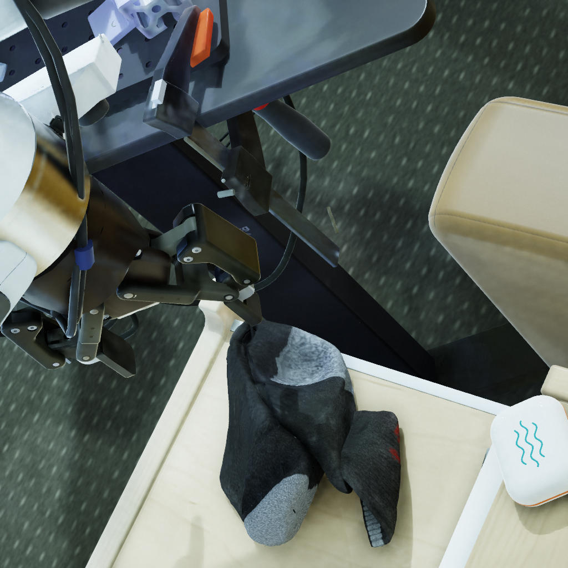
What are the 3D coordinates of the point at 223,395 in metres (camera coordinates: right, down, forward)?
(-0.041, 0.075, 1.008)

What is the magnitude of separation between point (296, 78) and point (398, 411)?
26.2cm

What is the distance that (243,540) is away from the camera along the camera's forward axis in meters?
0.948

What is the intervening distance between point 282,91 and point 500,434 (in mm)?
345

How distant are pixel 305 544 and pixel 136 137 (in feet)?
1.131

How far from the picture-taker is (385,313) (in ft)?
5.170

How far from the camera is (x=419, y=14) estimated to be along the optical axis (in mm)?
1018

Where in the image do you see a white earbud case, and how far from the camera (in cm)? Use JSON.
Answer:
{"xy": [520, 450], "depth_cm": 81.4}

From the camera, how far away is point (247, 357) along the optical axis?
0.951 metres

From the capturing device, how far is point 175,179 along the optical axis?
4.167ft

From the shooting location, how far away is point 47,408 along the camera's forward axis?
6.700 feet

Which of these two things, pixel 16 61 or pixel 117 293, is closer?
pixel 117 293

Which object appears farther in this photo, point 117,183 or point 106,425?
point 106,425

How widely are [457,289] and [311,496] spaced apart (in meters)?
0.926

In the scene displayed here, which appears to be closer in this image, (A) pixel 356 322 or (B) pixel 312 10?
(B) pixel 312 10

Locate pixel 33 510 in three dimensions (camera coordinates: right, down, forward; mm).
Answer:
(-334, 300, 1975)

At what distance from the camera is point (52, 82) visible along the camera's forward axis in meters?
0.730

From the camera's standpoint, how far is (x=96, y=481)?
1.943 meters
